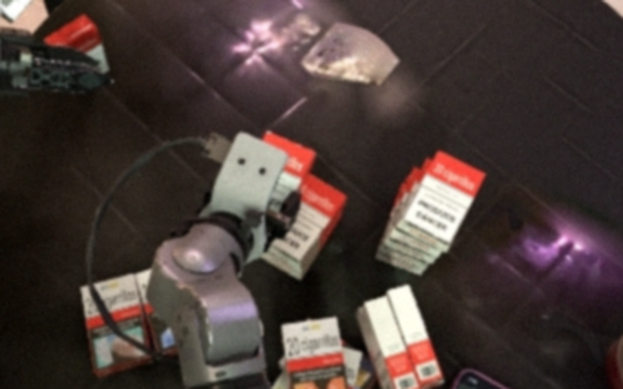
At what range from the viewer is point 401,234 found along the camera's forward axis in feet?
2.435

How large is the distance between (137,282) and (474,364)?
368 millimetres

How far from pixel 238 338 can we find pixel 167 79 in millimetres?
478

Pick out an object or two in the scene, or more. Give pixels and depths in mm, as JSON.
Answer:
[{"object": "translucent wrapper scrap", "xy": [348, 50], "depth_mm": 928}, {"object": "red white pack", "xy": [386, 349], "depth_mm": 673}]

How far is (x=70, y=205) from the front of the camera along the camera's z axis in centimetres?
82.6

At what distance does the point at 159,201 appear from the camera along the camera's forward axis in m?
0.833

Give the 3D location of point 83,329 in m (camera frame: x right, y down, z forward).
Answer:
(-0.238, 0.140, 0.768)

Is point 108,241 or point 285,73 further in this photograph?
point 285,73

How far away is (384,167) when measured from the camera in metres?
0.867

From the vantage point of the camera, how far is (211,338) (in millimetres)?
506

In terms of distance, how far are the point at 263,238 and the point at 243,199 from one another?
43 millimetres

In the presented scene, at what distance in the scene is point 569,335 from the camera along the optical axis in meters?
0.791

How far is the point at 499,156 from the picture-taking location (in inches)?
34.72

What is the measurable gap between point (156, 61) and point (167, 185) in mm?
178

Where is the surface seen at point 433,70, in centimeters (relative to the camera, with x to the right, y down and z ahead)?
(16.2, -16.4, 93.2)

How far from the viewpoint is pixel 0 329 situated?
2.507 ft
